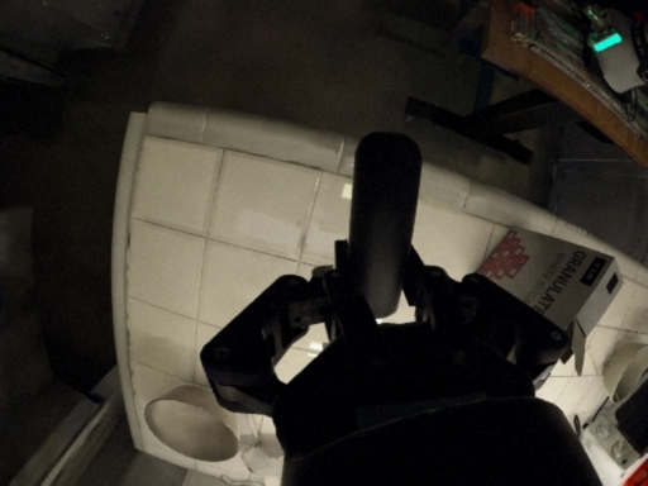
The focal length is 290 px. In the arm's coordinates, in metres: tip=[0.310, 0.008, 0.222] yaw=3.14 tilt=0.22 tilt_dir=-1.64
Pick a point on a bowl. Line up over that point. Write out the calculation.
Bowl: pixel (175, 419)
Spot straight below the gripper: (349, 220)
Offset right in the image ≈ -0.260 m
Offset up in the image ≈ -0.302 m
Image right, in the arm's axes = (cos(yaw), sin(yaw)) = (cos(3.14), sin(3.14)) = (-1.000, 0.002)
Image up, in the arm's axes = (-sin(yaw), cos(yaw)) = (-0.002, -1.000)
Move = offset right × image right + offset up × image up = -0.260 × (-1.000, 0.002) + (-0.302) × (-0.002, -1.000) = (0.261, 0.301) m
New position = tip + move = (0.310, 0.008) + (0.261, 0.301) = (0.571, 0.309) m
Length of the move = √(0.261² + 0.301²) = 0.398 m
Already lined up (within 0.02 m)? 0.398 ≥ 0.02, so no
